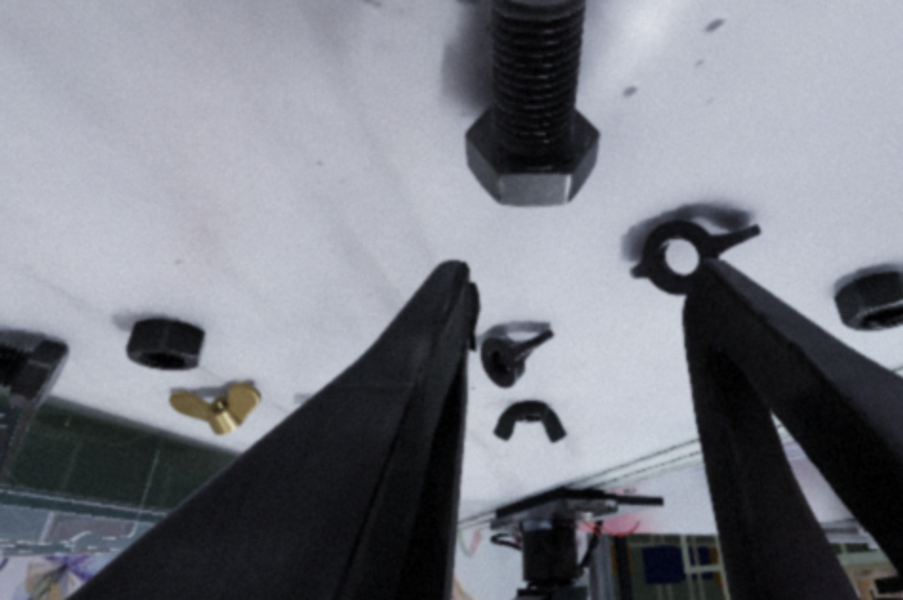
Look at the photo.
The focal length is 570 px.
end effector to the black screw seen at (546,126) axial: 2.4 cm
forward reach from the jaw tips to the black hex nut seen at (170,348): 6.4 cm
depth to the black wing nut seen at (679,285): 15.8 cm
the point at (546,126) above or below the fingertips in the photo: above
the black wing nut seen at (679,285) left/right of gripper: right
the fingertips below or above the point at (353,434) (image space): above
